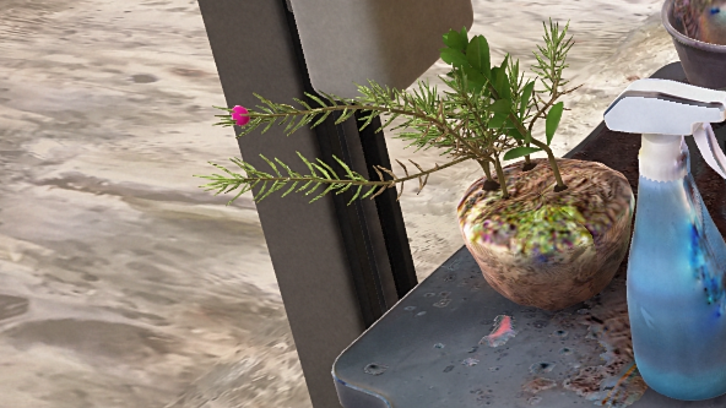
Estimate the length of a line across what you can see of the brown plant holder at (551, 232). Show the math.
Physical span ≈ 13.6 cm
Edges: (456, 219), (627, 244)
Span in the image = √((627 − 456)² + (244 − 219)²) = 173 px
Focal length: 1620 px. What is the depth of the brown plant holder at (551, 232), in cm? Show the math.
Depth = focal length × physical span / span in the image = 1620 × 13.6 / 173 = 127.4 cm
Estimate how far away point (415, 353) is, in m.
1.278
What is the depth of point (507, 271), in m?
1.246
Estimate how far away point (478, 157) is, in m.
1.245
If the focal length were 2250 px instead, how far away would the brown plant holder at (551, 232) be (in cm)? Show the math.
Depth = focal length × physical span / span in the image = 2250 × 13.6 / 173 = 176.9 cm
